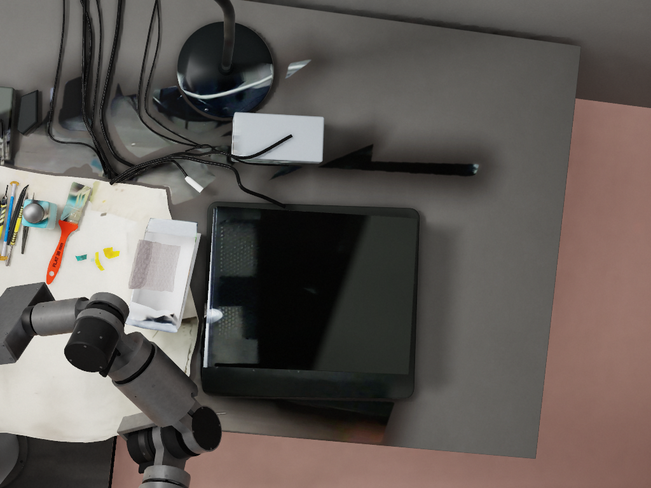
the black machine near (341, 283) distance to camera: 6ft
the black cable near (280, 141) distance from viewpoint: 6ft
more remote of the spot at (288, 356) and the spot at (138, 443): The spot at (288, 356)
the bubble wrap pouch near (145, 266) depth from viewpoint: 6ft
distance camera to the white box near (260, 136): 6ft
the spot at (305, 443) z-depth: 9ft
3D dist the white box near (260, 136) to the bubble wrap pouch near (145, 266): 1ft
